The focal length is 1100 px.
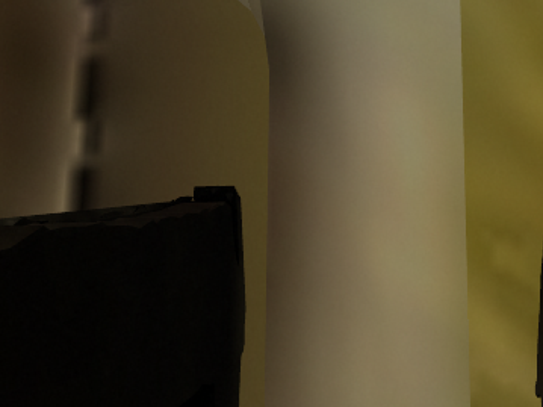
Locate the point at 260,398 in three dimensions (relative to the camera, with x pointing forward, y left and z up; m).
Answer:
(0.079, 0.001, -0.014)

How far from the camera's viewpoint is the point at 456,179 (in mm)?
69

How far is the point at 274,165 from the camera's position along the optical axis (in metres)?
0.07

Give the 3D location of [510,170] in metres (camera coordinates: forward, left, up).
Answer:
(0.081, -0.018, 0.002)

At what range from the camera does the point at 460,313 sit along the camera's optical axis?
0.07 m

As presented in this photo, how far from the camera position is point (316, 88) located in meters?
0.07

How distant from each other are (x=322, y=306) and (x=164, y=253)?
2.2 centimetres

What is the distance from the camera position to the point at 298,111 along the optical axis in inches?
2.83

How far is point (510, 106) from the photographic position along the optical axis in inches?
3.26

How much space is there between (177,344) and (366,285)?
2.0 centimetres

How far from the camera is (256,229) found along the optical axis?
8.3cm

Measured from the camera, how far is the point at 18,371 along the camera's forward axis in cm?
3.1

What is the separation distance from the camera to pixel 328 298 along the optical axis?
0.07 meters

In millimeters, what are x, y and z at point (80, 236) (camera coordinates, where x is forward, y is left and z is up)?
(36, 6, -1)
